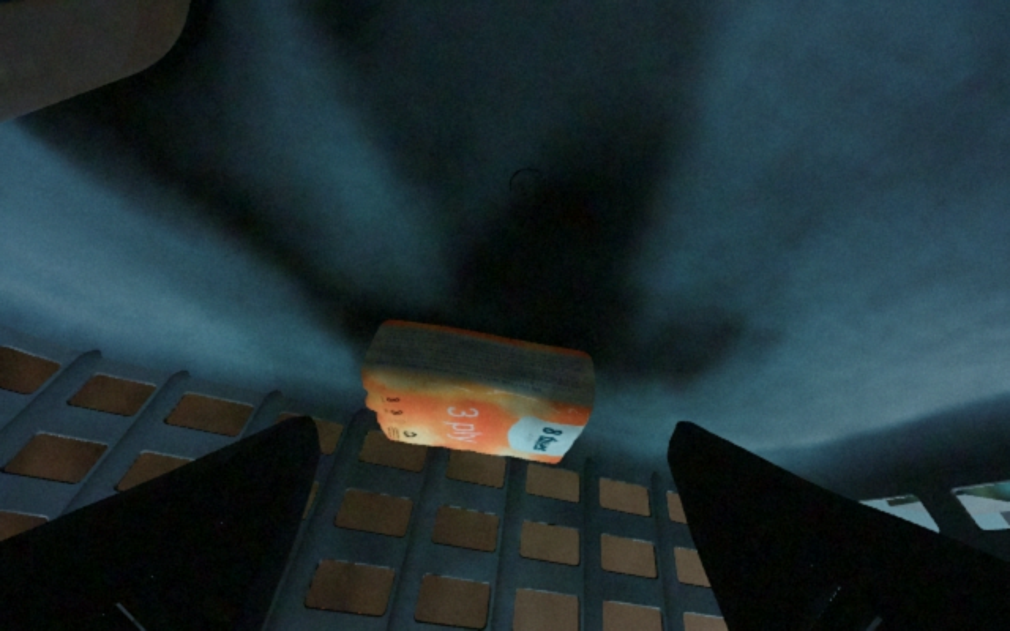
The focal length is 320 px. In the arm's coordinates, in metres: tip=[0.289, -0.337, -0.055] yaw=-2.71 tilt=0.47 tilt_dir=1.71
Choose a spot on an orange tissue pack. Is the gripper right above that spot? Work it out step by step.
Orange tissue pack: pixel (538, 407)
Going straight down, the gripper lands at: (506, 397)
Offset right in the image ≈ 0.010 m
Offset up in the image ≈ -0.002 m
Image right, in the arm's axes = (cos(yaw), sin(yaw)) = (cos(-2.71), sin(-2.71)) = (-0.908, -0.418)
Image up, in the arm's axes = (-sin(yaw), cos(yaw)) = (0.418, -0.908)
Move = offset right * image right + offset up * image up = 0.010 * (-0.908, -0.418) + (-0.002) * (0.418, -0.908) = (-0.010, -0.002) m
New position = tip + move = (0.289, -0.337) + (-0.010, -0.002) = (0.279, -0.339) m
Distance to move = sqrt((-0.010)^2 + (-0.002)^2) = 0.010 m
Lined up (within 0.02 m)? 0.010 < 0.02, so yes
